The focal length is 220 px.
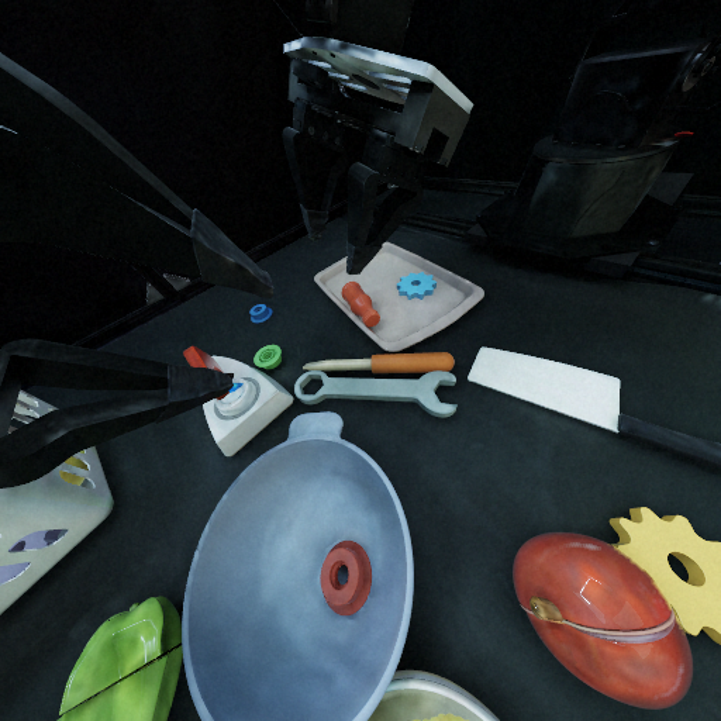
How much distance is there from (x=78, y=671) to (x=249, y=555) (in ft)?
0.257

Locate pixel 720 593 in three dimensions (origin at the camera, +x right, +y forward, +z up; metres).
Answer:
(0.179, 0.110, -0.116)

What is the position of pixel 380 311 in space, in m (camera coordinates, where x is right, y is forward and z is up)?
(0.027, 0.294, 0.064)

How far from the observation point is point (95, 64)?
26.0cm

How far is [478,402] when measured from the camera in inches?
7.91

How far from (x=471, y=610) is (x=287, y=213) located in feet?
2.028

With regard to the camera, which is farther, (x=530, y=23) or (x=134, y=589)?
(x=530, y=23)

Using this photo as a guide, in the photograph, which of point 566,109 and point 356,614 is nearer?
point 356,614

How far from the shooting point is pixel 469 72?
0.389m

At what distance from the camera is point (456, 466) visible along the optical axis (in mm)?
173

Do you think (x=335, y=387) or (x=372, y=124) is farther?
(x=335, y=387)

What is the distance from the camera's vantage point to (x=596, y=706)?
104 mm

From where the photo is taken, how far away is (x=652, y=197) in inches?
11.28

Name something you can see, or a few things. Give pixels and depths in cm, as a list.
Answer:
- blue grey toy pot (254, 561): 14.7 cm
- red toy (655, 656): 7.9 cm
- green toy (134, 634): 12.1 cm
- white toy cleaver (558, 392): 18.7 cm
- grey wrench (416, 393): 20.5 cm

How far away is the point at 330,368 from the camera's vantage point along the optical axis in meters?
0.238

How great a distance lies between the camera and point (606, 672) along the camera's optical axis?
0.276ft

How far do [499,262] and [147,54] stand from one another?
1.728ft

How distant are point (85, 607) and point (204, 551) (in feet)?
0.456
